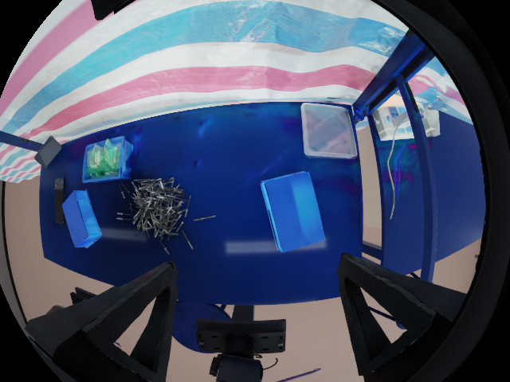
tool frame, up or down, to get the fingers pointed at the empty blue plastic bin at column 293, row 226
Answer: Down
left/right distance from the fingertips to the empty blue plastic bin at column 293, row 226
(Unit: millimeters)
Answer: Right: 73 mm
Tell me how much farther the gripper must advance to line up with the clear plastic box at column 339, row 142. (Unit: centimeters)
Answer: Approx. 31.9 cm
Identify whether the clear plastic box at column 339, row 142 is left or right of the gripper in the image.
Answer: Right
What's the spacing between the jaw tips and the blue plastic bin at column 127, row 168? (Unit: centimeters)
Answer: Approx. 41.2 cm
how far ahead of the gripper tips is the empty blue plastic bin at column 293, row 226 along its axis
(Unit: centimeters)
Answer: Approx. 20.7 cm
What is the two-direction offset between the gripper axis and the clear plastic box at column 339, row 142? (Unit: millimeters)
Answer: Right: 195 mm and up: 34 mm
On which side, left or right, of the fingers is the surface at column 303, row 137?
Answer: Right
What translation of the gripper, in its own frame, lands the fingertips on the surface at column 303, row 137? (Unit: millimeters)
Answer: Right: 110 mm, up: 39 mm and forward: 325 mm
